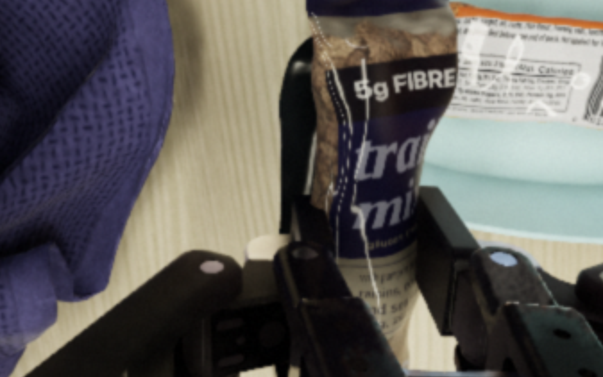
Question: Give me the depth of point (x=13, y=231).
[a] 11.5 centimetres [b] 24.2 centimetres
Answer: b

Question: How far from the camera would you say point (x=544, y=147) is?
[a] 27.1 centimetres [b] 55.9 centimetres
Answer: a

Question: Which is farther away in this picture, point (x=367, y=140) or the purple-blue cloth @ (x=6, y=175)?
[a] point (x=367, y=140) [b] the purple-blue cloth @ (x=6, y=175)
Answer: b

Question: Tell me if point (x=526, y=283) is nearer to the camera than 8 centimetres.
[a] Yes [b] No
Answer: b

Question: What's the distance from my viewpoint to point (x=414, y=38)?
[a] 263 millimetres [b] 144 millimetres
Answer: b

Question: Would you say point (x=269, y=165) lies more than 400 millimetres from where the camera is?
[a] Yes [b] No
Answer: b

